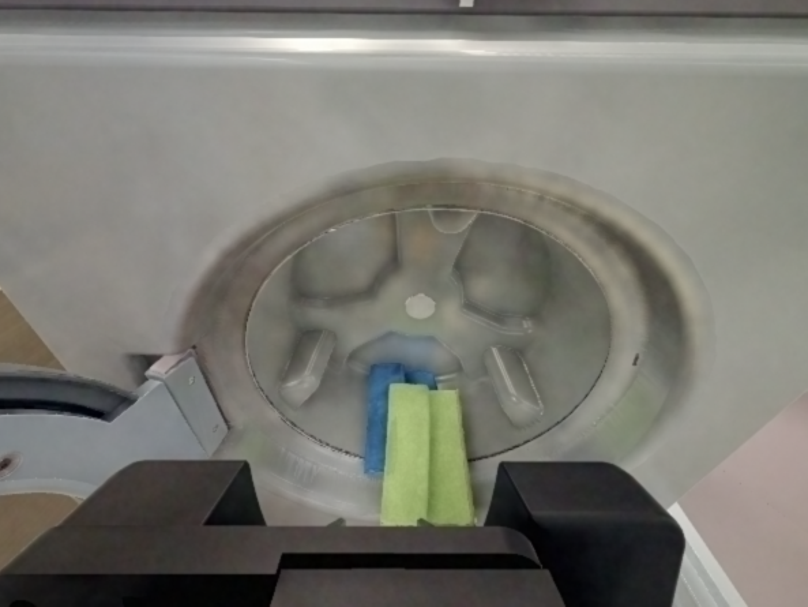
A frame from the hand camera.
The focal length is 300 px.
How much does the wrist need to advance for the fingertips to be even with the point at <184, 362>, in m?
0.04 m.
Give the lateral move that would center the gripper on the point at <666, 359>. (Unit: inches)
6 in to the right.
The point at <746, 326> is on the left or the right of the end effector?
Right.
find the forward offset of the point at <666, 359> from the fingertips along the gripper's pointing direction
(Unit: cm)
4 cm.
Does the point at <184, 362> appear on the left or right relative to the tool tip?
Left.
